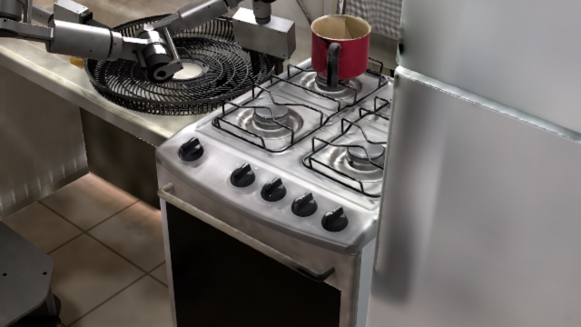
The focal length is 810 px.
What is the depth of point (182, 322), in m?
1.911
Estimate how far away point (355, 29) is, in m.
1.879
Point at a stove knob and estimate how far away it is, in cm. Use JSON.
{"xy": [270, 188], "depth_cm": 151.7}
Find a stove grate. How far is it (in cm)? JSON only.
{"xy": [380, 107], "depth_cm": 179.9}
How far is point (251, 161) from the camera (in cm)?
161.9
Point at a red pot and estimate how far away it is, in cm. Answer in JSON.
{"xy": [342, 60], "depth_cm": 179.5}
